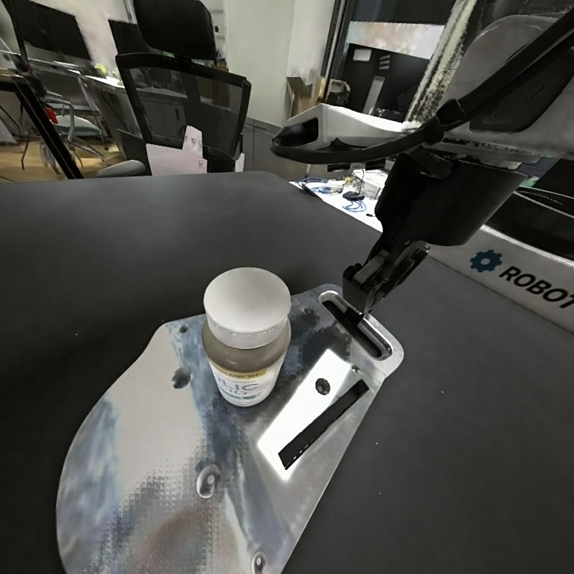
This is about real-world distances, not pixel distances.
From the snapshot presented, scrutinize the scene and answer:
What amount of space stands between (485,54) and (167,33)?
1105mm

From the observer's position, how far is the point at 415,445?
161 mm

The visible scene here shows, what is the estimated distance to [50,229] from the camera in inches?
10.92

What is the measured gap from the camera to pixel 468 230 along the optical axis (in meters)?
0.122

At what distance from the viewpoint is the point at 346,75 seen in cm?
131.6

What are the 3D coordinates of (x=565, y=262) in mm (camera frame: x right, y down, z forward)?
(445, -39, 289)

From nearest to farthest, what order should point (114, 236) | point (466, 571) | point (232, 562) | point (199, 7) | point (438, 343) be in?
1. point (232, 562)
2. point (466, 571)
3. point (438, 343)
4. point (114, 236)
5. point (199, 7)

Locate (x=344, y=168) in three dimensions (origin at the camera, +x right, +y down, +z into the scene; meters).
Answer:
(0.048, -0.099, 0.151)

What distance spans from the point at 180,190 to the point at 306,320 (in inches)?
18.21

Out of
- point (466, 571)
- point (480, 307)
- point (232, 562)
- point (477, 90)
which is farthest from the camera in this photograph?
point (480, 307)

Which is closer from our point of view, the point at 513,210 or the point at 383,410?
the point at 383,410

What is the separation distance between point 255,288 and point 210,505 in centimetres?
13.4

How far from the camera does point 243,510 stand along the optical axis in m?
0.108

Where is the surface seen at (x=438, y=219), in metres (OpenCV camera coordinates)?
(0.099, -0.044, 0.118)

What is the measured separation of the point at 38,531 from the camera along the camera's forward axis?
10.4cm

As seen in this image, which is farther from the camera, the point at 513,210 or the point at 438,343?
the point at 513,210

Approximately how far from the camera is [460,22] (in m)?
0.085

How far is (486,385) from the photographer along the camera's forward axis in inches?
8.36

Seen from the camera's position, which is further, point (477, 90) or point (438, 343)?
point (438, 343)

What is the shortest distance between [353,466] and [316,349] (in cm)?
9.3

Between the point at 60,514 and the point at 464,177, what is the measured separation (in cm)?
28.9

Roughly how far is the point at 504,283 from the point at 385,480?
0.429 m

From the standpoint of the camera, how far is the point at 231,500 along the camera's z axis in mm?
110
